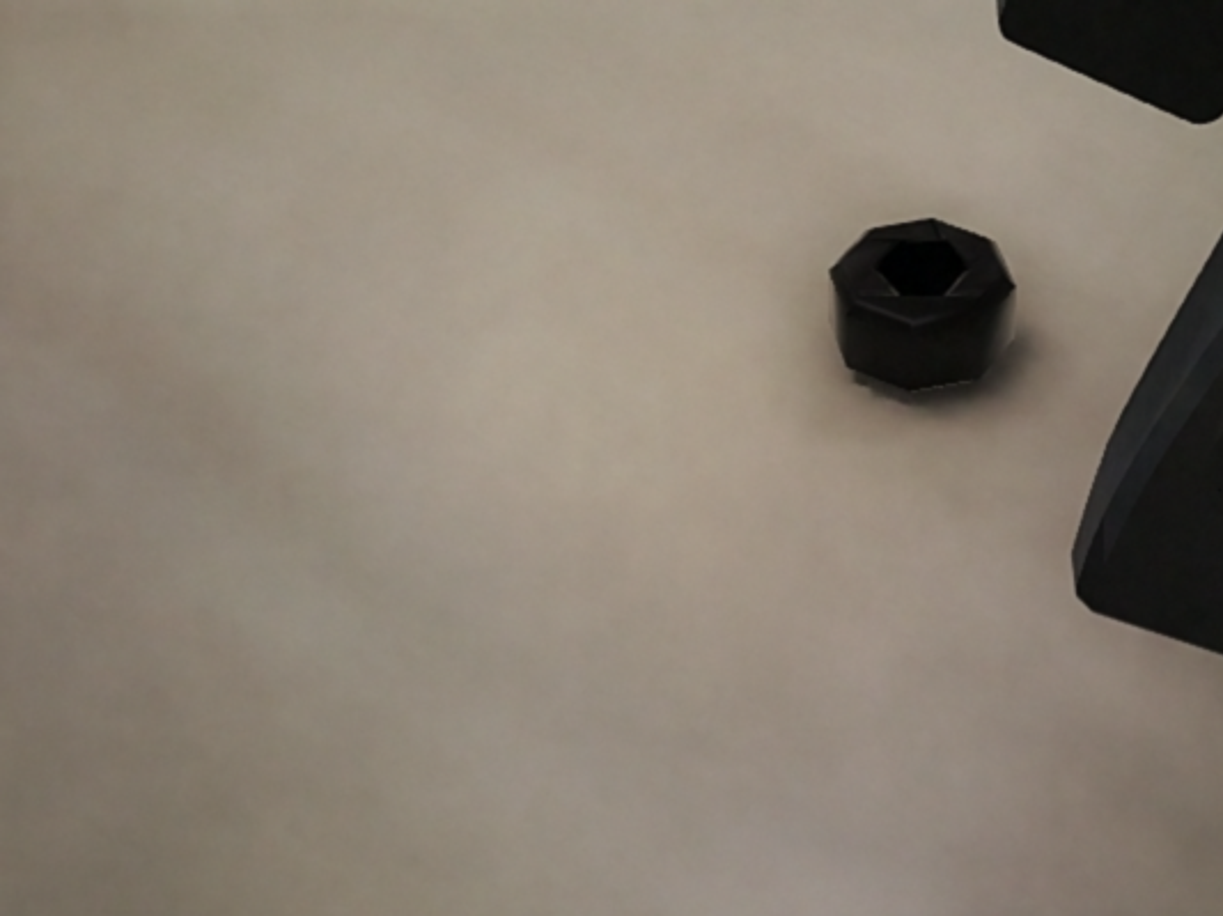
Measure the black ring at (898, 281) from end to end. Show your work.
Actual size: about 2.0 cm
Edge pixels: (828, 320), (1016, 289)
Size in pixels = sqrt((1016 - 828)^2 + (320 - 289)^2) = 191 px
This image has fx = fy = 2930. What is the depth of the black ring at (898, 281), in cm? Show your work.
Distance from the camera = focal length * actual size / size in pixels = 2930 * 2.0 / 191 = 30.7 cm
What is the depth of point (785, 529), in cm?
28.8
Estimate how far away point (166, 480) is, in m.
0.30
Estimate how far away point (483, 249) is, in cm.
32.2
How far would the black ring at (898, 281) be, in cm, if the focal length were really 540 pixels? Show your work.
Distance from the camera = focal length * actual size / size in pixels = 540 * 2.0 / 191 = 5.7 cm
